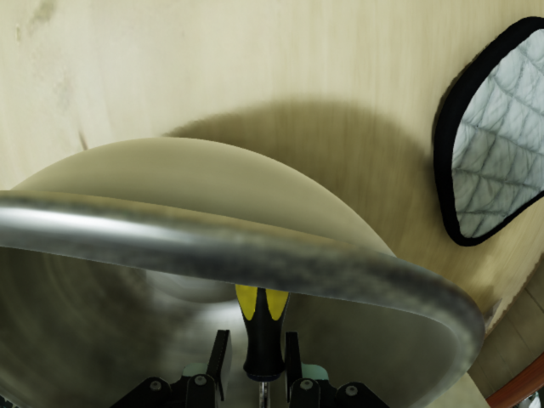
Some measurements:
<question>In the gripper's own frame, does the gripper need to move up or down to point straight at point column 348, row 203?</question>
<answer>Up</answer>
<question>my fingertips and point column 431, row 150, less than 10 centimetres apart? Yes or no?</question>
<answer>No</answer>
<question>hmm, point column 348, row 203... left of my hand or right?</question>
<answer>Right</answer>
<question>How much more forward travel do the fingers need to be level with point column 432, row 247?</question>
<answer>2.4 inches</answer>
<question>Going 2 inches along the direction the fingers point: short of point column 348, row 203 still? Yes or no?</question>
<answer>No</answer>
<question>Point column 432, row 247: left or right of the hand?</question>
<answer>Right</answer>
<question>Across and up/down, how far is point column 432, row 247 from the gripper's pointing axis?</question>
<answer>5.6 inches to the right / 1.3 inches up</answer>
